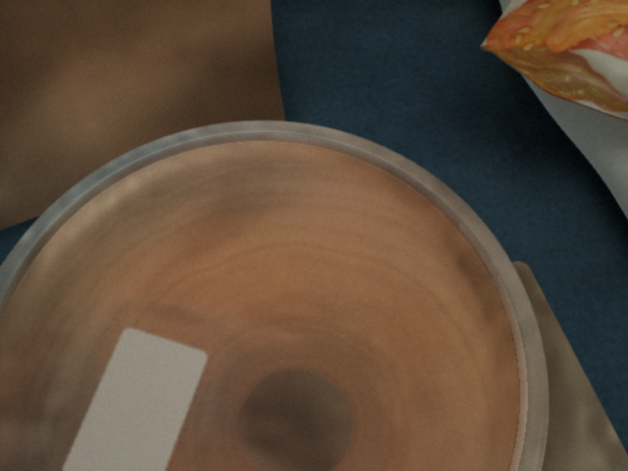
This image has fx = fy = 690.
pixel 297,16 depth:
24.9 cm
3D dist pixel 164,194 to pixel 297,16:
15.4 cm
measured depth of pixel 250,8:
17.6 cm
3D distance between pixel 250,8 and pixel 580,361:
13.0 cm
